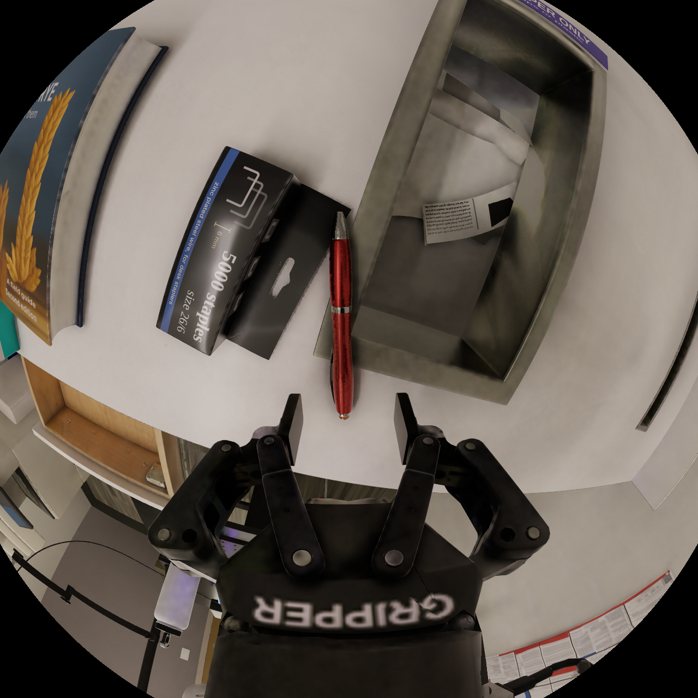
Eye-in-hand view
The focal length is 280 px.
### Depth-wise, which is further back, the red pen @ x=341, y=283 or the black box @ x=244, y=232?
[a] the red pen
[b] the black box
a

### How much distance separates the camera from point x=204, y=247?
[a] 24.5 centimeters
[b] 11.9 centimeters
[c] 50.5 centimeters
b

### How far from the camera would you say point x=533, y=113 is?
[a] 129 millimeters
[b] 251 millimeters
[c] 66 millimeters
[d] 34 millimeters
b

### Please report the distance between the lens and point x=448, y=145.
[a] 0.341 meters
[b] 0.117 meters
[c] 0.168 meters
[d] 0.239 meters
d

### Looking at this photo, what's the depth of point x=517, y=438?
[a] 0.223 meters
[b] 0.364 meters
a

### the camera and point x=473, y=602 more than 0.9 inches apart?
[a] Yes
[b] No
a

